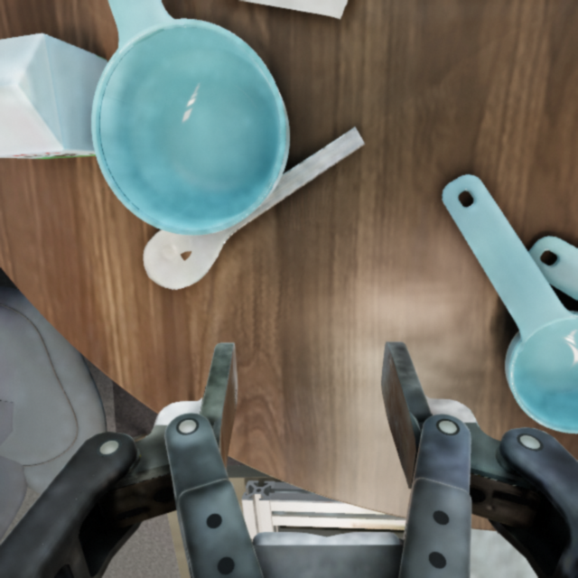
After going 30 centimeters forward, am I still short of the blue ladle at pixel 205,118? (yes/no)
No
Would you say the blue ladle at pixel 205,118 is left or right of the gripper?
Going by the photo, left.
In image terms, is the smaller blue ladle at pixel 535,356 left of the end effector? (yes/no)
No
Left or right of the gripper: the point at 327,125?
Easy: right.
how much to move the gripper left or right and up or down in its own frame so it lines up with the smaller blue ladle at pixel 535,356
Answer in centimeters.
The gripper should go 13 centimeters to the right and 5 centimeters down.
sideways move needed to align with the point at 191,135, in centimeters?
6 centimeters to the left, roughly.
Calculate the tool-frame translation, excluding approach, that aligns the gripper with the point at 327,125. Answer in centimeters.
In gripper coordinates, pointing the fingers straight at the point at 327,125 calls for a shift of 1 centimeter to the right and 6 centimeters up.
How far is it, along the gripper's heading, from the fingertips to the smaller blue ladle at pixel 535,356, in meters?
Around 0.08 meters to go.
